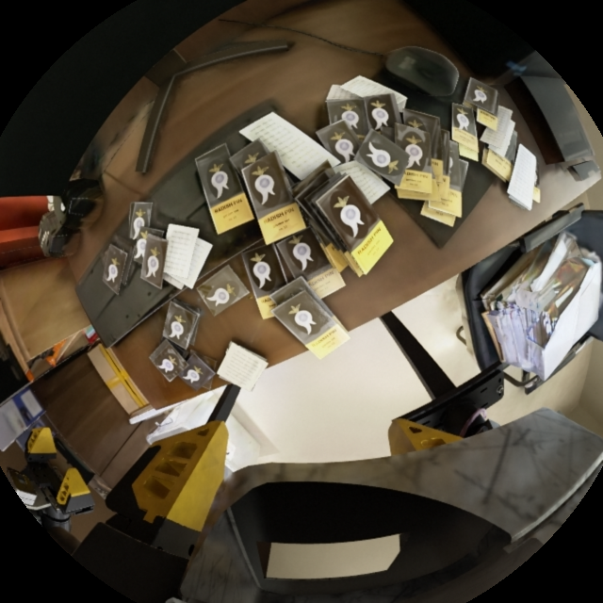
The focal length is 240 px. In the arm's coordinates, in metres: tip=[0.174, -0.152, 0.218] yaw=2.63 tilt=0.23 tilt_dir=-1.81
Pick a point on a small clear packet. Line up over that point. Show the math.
Small clear packet: at (174, 320)
Going straight down, the gripper lands at: (314, 315)
Gap right in the picture: about -0.183 m
Gap up in the picture: about -0.013 m
Picture right, in the arm's axes = (cos(yaw), sin(yaw)) = (cos(2.63), sin(2.63)) = (-0.872, 0.490)
Picture up, in the arm's axes = (-sin(yaw), cos(yaw)) = (-0.490, -0.872)
Move = gap right * picture right + gap up * picture up = -0.183 * (-0.872, 0.490) + (-0.013) * (-0.490, -0.872) = (0.166, -0.078) m
New position = tip + move = (0.174, -0.152) + (0.166, -0.078) = (0.340, -0.230) m
Distance to move = sqrt(0.166^2 + (-0.078)^2) = 0.183 m
Lined up before moving (within 0.02 m)? 0.183 >= 0.02, so no
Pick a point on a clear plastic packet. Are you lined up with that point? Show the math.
Clear plastic packet: at (218, 292)
Going straight down, the gripper lands at: (314, 315)
Gap right in the picture: about -0.117 m
Gap up in the picture: about 0.024 m
Picture right, in the arm's axes = (cos(yaw), sin(yaw)) = (cos(2.63), sin(2.63)) = (-0.872, 0.490)
Picture up, in the arm's axes = (-sin(yaw), cos(yaw)) = (-0.490, -0.872)
Move = gap right * picture right + gap up * picture up = -0.117 * (-0.872, 0.490) + 0.024 * (-0.490, -0.872) = (0.090, -0.078) m
New position = tip + move = (0.174, -0.152) + (0.090, -0.078) = (0.264, -0.230) m
Distance to move = sqrt(0.090^2 + (-0.078)^2) = 0.119 m
Lined up (within 0.02 m)? 0.119 >= 0.02, so no
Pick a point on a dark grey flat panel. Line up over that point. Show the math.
Dark grey flat panel: at (103, 314)
Going straight down, the gripper lands at: (314, 315)
Gap right in the picture: about -0.331 m
Gap up in the picture: about -0.008 m
Picture right, in the arm's axes = (cos(yaw), sin(yaw)) = (cos(2.63), sin(2.63)) = (-0.872, 0.490)
Picture up, in the arm's axes = (-sin(yaw), cos(yaw)) = (-0.490, -0.872)
Move = gap right * picture right + gap up * picture up = -0.331 * (-0.872, 0.490) + (-0.008) * (-0.490, -0.872) = (0.293, -0.155) m
New position = tip + move = (0.174, -0.152) + (0.293, -0.155) = (0.467, -0.307) m
Distance to move = sqrt(0.293^2 + (-0.155)^2) = 0.331 m
Lined up before moving (within 0.02 m)? 0.331 >= 0.02, so no
